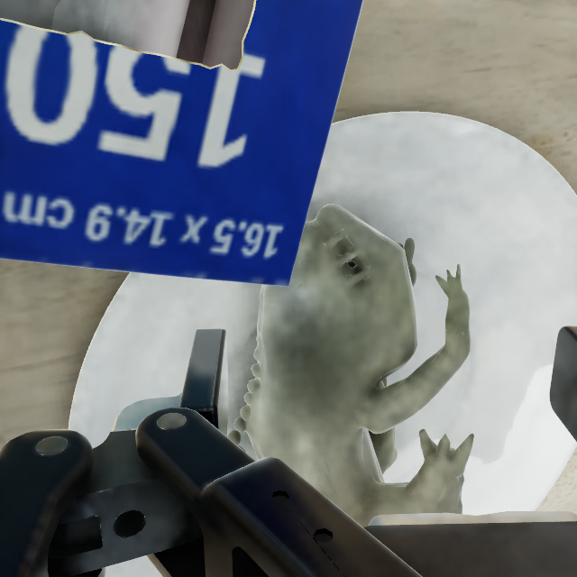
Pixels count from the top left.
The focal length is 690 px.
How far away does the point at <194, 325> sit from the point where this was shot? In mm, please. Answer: ~187 mm
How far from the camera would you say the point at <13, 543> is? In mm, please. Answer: ~87 mm
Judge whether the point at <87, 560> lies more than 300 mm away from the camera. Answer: No
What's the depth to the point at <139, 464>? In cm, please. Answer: ~11.2 cm
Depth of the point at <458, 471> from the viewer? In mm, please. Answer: ~179 mm
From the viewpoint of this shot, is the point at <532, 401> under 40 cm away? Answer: Yes
